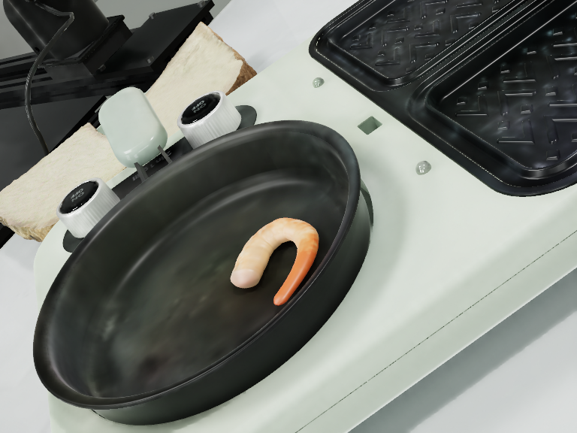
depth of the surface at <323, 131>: 360 mm
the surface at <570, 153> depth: 307 mm
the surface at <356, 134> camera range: 384 mm
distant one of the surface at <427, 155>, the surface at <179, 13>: the surface at <179, 13>
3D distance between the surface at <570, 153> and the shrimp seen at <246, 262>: 140 mm
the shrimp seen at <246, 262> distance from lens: 351 mm
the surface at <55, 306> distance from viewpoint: 373 mm
